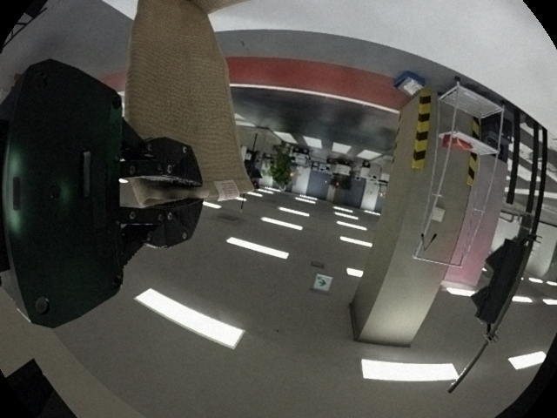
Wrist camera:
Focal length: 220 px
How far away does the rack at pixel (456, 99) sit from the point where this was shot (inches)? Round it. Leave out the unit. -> 47
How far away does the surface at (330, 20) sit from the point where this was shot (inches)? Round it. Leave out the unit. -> 12
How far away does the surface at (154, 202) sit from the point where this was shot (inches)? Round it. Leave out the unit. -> 7
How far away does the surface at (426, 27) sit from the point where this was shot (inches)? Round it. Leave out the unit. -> 9
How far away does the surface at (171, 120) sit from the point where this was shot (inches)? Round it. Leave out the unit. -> 8
